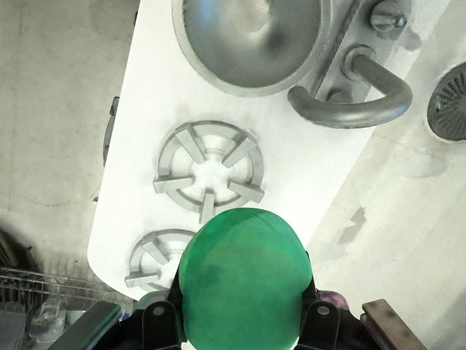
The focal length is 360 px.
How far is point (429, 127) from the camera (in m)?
0.968
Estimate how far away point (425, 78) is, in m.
0.894
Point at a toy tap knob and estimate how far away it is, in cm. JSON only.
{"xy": [383, 20], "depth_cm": 33.5}
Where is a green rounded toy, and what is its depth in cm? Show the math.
Pixel: (265, 281)
Opposite edges: (178, 271), (301, 300)
Apparent size = √((301 − 178)² + (300 − 271)²) = 126 px
Actual size ≈ 5.0 cm
Depth = focal length × actual size / apparent size = 360 × 5.0 / 126 = 14.3 cm
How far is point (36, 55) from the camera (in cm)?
77.1
